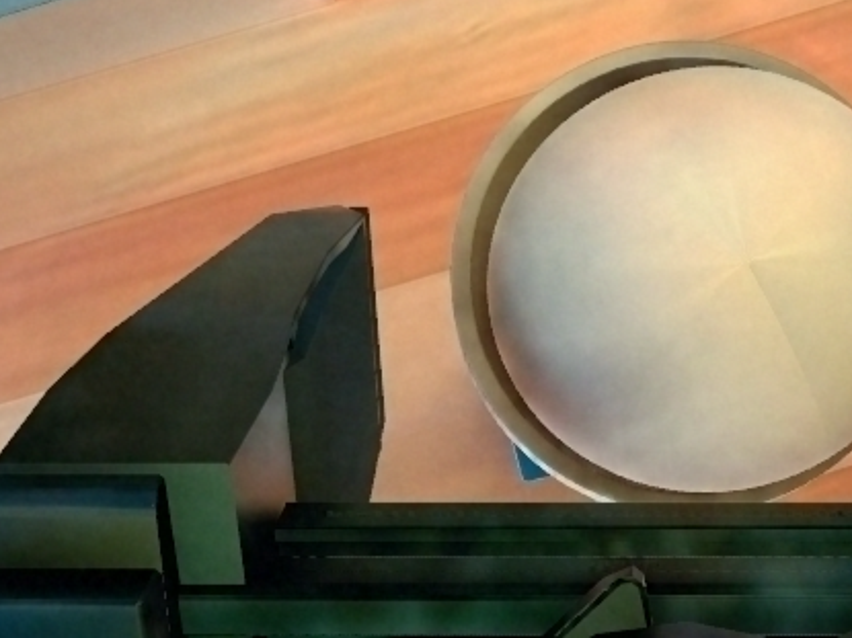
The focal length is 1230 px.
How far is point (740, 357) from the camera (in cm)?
9.6
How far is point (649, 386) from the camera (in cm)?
9.7
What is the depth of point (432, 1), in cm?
25.5
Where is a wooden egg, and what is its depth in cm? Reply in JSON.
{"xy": [744, 335], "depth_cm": 9.6}
